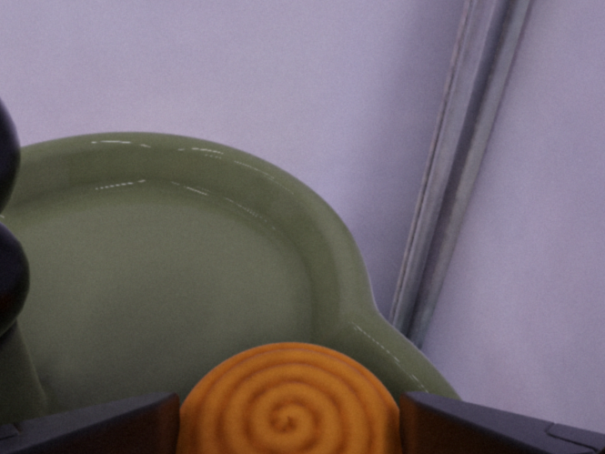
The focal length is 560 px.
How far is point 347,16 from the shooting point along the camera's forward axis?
1.176ft

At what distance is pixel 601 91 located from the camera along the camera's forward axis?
243 mm

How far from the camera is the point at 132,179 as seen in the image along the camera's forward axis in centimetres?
17.8

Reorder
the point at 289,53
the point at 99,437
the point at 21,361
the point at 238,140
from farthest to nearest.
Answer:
the point at 238,140 → the point at 289,53 → the point at 21,361 → the point at 99,437

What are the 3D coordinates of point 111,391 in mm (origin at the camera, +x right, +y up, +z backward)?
(-42, -36, -123)

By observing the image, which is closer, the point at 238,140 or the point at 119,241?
the point at 119,241

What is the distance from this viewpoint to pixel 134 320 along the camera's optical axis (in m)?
0.138

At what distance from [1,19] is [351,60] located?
23.3 cm

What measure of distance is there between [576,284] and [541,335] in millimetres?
38

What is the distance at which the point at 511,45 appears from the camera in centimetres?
33.5

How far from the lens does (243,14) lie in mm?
360

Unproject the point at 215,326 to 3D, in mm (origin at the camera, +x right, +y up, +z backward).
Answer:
(-22, -25, -140)

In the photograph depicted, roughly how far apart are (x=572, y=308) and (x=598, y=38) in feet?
0.398

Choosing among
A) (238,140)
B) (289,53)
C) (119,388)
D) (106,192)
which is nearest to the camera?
(119,388)

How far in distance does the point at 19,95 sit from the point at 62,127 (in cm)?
3.5

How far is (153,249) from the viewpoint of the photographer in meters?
0.158

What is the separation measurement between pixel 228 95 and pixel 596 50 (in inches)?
9.10

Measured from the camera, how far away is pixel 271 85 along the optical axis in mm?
386

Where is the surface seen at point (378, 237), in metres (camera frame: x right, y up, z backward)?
(0.062, -0.008, -0.454)

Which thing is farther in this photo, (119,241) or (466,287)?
(466,287)

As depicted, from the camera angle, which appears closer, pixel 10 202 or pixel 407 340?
pixel 407 340

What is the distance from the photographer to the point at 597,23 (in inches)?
9.95
